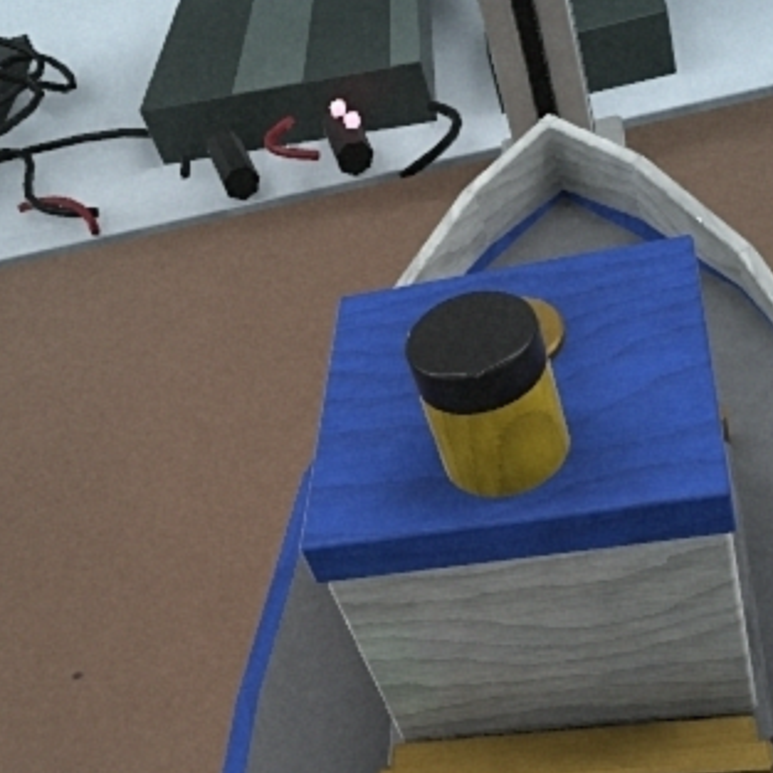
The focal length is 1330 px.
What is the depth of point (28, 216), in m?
0.82
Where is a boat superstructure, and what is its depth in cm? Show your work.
Pixel: (551, 433)
Edges: (303, 557), (738, 488)
Span in the image = sqrt((738 - 303)^2 + (557 - 488)^2) = 440 px
Real span ≈ 5.6 cm
Distance from the camera = focal length * real span / span in the image = 1330 * 5.6 / 440 = 16.9 cm
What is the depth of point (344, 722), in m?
0.22
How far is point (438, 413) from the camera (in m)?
0.17
